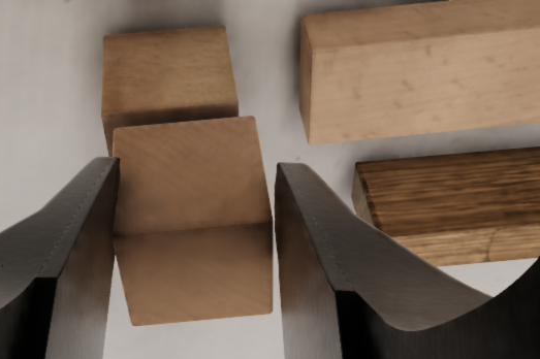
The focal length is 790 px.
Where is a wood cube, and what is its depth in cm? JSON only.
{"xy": [176, 270], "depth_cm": 15.2}
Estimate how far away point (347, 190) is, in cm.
23.9
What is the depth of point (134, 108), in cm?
17.1
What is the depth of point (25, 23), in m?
0.189
